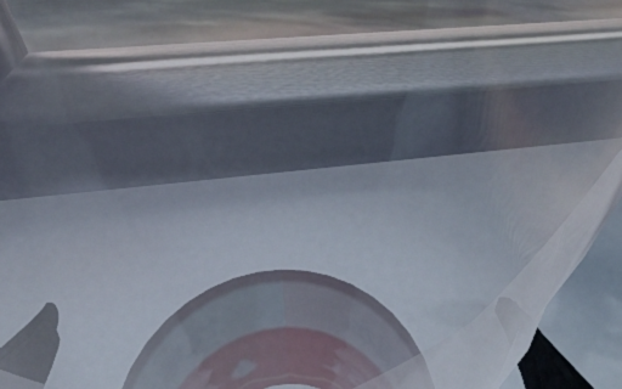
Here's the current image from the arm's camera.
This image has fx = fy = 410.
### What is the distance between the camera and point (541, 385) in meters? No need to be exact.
Roughly 0.07 metres.

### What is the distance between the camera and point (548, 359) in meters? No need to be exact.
Roughly 0.07 metres.

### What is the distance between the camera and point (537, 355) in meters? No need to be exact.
Roughly 0.07 metres.

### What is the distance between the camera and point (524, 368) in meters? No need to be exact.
Roughly 0.08 metres.

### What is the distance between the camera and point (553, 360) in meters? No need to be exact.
Roughly 0.07 metres.

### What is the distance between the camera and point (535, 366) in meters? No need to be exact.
Roughly 0.07 metres.

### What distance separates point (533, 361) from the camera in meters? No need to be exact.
0.07 metres from the camera.

